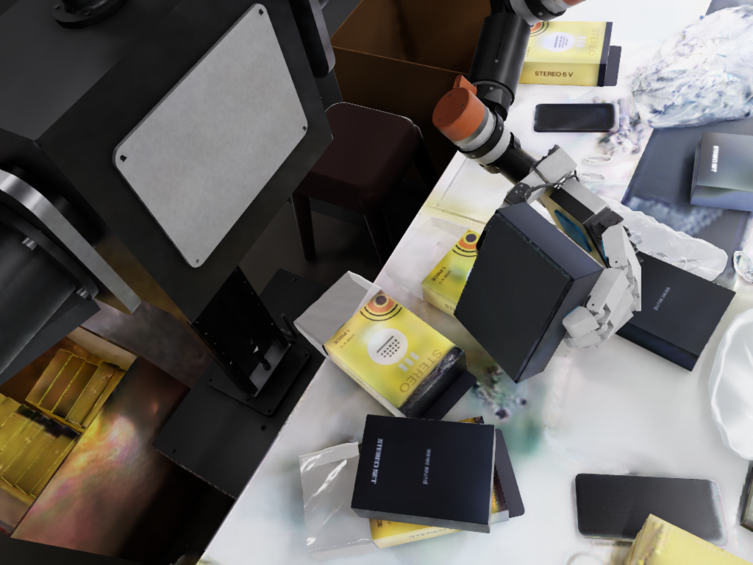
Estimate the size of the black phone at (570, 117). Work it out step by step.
Physical size: about 15.5 cm
Endpoints: (534, 117), (619, 117)
Size in the image = 619 - 534 = 85 px
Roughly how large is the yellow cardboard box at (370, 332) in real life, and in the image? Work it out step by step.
Physical size: about 28.4 cm
Endpoints: (323, 293), (454, 404)
Size in the image = sqrt((454 - 323)^2 + (404 - 293)^2) = 172 px
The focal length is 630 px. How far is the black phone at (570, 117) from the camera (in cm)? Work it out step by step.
Depth = focal length * physical size / size in the image = 630 * 15.5 / 85 = 114.9 cm
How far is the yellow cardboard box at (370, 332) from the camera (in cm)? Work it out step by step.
Depth = focal length * physical size / size in the image = 630 * 28.4 / 172 = 104.0 cm
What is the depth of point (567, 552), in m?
0.812
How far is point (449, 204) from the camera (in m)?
1.166
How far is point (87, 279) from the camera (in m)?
0.569
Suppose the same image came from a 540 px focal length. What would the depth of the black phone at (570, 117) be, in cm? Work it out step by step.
Depth = focal length * physical size / size in the image = 540 * 15.5 / 85 = 98.5 cm
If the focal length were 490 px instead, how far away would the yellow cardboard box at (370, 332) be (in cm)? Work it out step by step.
Depth = focal length * physical size / size in the image = 490 * 28.4 / 172 = 80.9 cm
